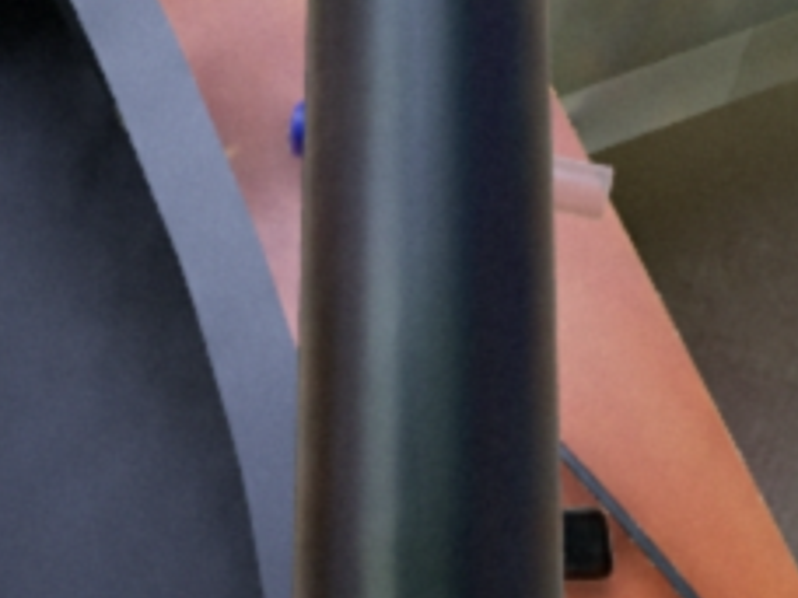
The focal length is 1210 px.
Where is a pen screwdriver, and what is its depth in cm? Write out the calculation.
Position in the image: (418, 438)
Endpoints: (297, 423), (560, 423)
Span in the image = 560 - 297 = 263 px
True span: about 1.8 cm
Depth = focal length * true span / span in the image = 1210 * 1.8 / 263 = 8.3 cm
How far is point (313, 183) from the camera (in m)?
0.09
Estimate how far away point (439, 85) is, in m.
0.09
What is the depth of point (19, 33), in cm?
40.0
